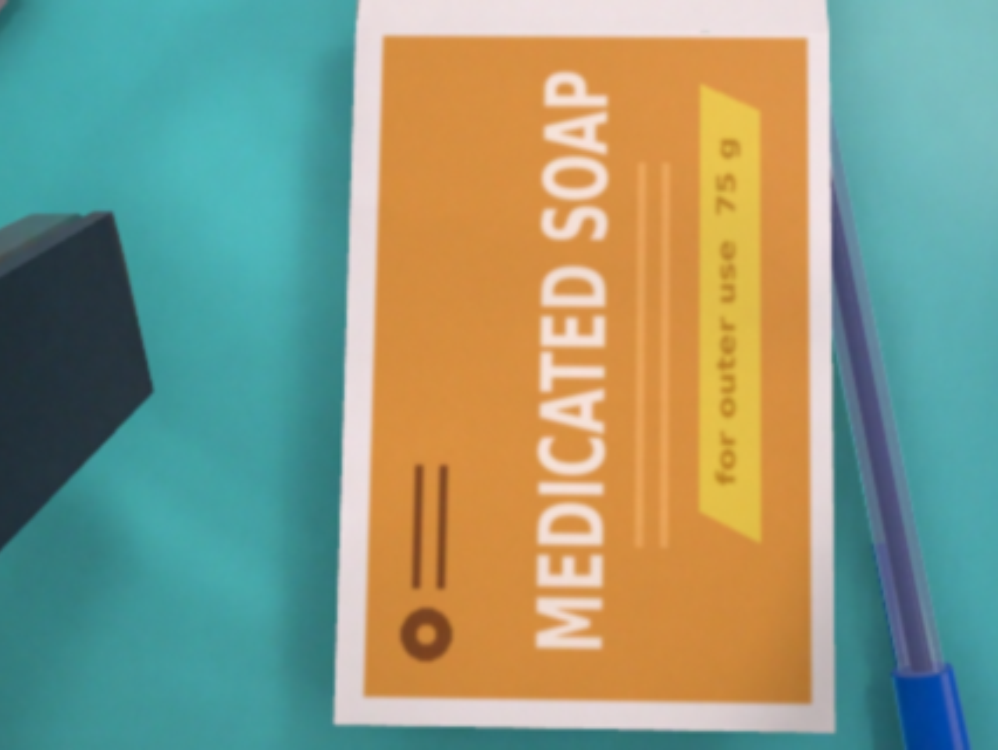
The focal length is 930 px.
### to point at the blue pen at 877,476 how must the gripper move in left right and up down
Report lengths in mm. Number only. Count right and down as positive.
41, 36

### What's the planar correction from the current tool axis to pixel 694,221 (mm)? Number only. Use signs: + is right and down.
12, -3

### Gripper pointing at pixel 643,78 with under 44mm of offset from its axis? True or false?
true

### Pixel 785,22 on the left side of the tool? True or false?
false

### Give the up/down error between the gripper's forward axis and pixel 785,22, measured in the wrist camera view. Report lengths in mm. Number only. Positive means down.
-25

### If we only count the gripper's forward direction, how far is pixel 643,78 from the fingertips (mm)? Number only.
28

